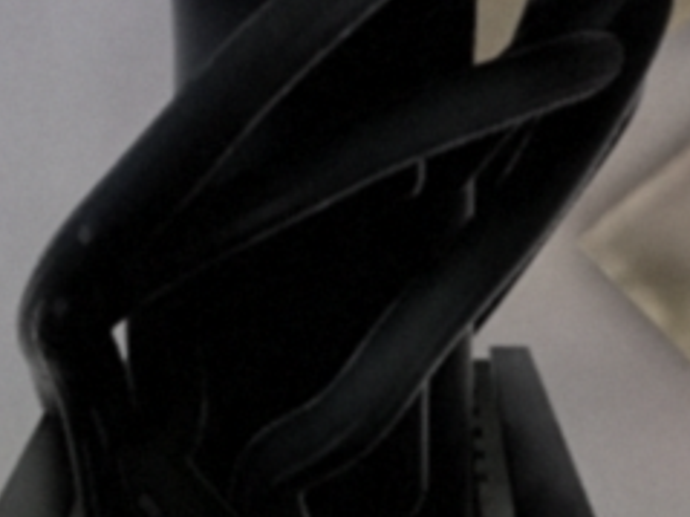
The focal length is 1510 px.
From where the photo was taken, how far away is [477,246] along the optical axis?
0.138 metres

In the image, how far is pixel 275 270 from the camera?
5.76 inches

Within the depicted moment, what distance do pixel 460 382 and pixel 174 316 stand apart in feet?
0.104

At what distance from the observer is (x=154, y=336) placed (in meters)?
0.141

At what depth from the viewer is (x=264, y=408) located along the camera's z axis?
0.486 ft

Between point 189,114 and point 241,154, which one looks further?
point 241,154

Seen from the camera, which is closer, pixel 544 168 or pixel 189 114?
pixel 189 114

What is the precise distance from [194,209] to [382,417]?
0.026 meters

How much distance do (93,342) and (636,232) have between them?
26.3cm

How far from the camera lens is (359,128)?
13.4cm

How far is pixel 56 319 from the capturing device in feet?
0.416

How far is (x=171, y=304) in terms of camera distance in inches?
5.63

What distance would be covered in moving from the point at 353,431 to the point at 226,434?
20 mm

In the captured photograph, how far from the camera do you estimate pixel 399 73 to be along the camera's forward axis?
0.146 meters

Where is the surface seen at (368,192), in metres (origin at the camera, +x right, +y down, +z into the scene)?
(0.002, -0.006, 0.146)

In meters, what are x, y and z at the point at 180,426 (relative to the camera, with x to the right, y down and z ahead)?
(-0.015, 0.015, 0.137)

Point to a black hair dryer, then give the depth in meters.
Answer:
[122,215], 0.122 meters
